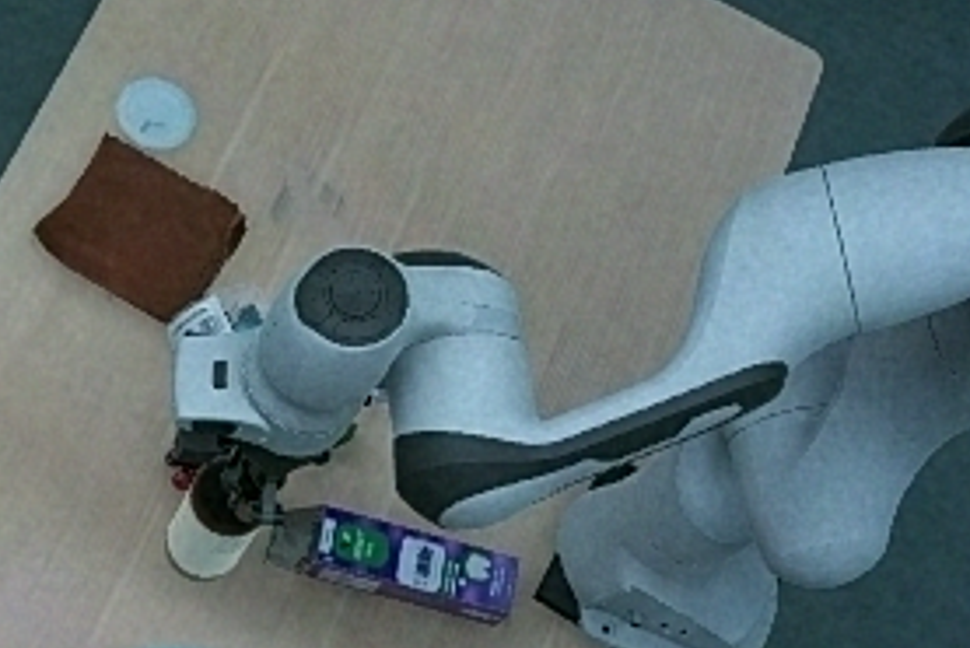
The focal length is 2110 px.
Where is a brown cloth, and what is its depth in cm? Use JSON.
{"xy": [124, 201], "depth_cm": 198.9}
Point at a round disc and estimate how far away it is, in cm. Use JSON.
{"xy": [152, 110], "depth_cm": 203.8}
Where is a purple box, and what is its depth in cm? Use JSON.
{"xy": [470, 572], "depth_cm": 191.0}
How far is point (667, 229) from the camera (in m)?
2.15
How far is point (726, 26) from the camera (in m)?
2.27
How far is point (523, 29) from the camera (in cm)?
219.3
